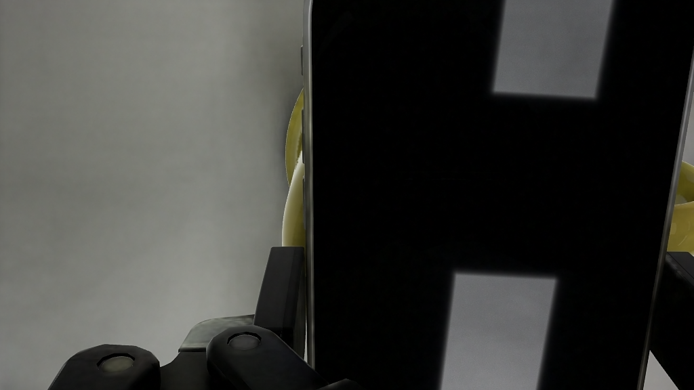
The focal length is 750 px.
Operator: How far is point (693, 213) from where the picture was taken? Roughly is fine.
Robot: 0.19 meters
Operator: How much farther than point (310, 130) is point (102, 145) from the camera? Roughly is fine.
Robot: 0.11 meters
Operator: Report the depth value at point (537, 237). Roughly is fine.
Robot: 0.15 meters
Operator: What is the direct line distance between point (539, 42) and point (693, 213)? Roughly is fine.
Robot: 0.08 meters
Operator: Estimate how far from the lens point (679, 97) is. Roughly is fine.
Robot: 0.14 meters
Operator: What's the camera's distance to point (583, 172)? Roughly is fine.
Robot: 0.15 meters
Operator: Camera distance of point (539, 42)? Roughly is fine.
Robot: 0.14 meters
